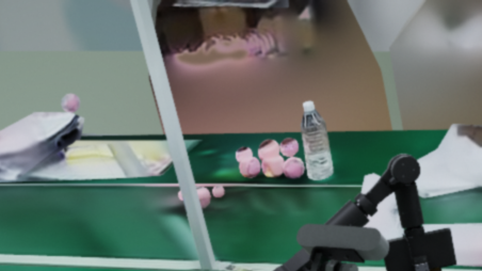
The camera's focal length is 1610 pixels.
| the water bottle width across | 0.07 metres |
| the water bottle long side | 0.23 metres |
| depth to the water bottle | 4.46 metres |
